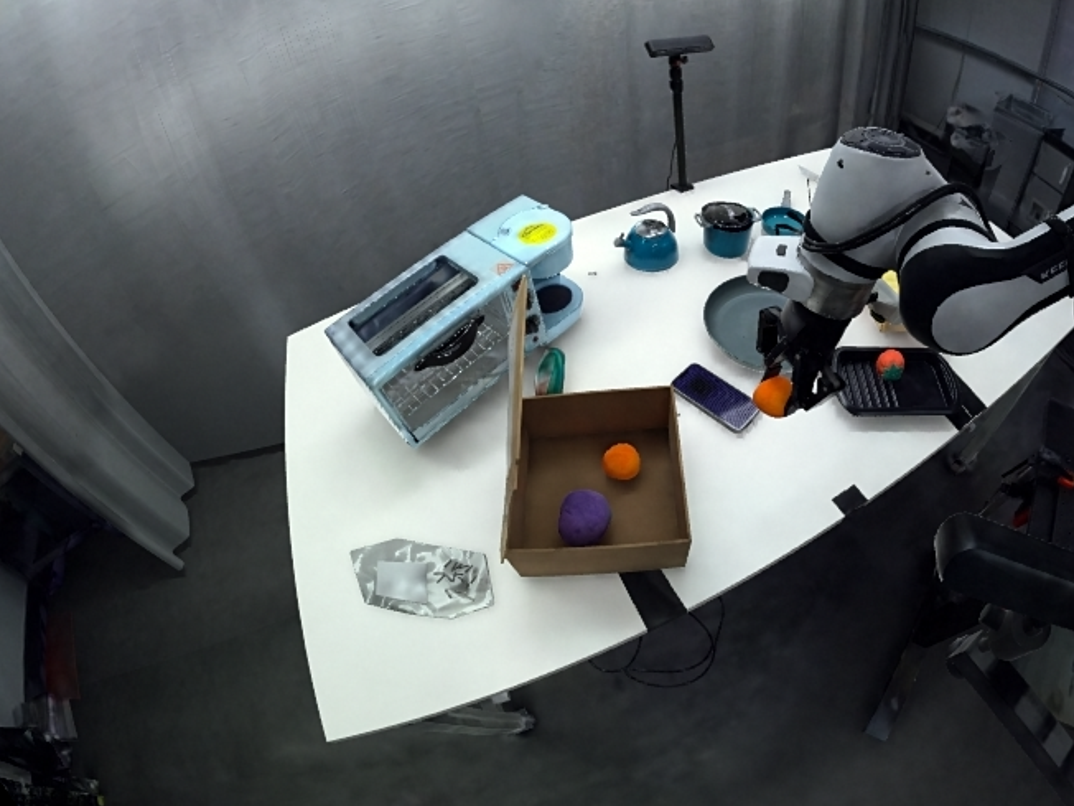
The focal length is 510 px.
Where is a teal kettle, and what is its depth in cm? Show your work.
Location: (666, 257)
Endpoints: (612, 243), (673, 234)
Apparent size = sqrt((673 - 612)^2 + (243 - 234)^2) = 62 px
Real size: about 13.2 cm
Depth = focal length * real size / apparent size = 510 * 13.2 / 62 = 108.6 cm
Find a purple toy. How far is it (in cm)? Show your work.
Location: (590, 515)
Endpoints: (558, 518), (611, 518)
Apparent size = 611 - 558 = 53 px
Real size: about 7.1 cm
Depth = focal length * real size / apparent size = 510 * 7.1 / 53 = 68.3 cm
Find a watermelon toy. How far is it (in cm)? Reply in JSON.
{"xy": [555, 378], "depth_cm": 84.4}
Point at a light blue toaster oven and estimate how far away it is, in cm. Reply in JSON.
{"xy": [466, 295], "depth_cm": 75.9}
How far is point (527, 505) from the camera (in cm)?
74.1
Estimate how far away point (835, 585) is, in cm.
129.2
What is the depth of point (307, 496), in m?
0.78
